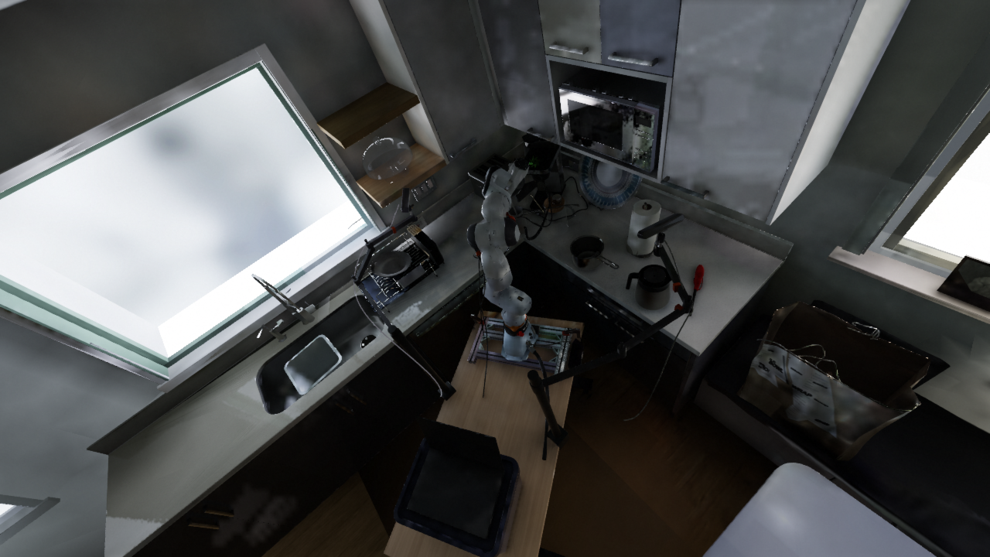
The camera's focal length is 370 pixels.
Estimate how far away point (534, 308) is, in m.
2.736
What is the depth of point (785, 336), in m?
1.631
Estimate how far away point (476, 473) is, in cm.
136.9
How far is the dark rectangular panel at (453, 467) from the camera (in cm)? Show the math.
Physical size: about 34.9 cm
Edge pixels: (439, 521), (464, 429)
Size in pixels = sqrt((464 - 439)^2 + (521 - 429)^2) = 95 px
Distance from the camera = focal length * physical size / size in pixels = 370 * 34.9 / 95 = 135.9 cm
